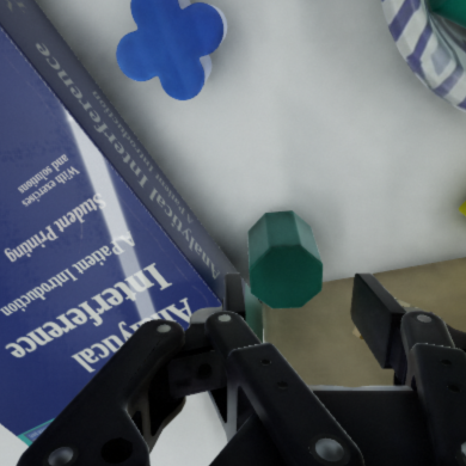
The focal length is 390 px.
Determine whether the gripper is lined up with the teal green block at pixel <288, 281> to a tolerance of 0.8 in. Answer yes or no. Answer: yes
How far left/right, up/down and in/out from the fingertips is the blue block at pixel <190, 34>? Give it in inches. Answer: left: 1.7 in; up: 4.0 in; forward: 0.3 in
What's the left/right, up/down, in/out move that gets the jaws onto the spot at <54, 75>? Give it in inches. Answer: left: 4.0 in; up: 3.5 in; forward: 0.8 in
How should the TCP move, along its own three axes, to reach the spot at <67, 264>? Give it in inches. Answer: left: 4.3 in; up: 0.0 in; forward: 1.1 in
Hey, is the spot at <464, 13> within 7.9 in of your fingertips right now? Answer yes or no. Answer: yes
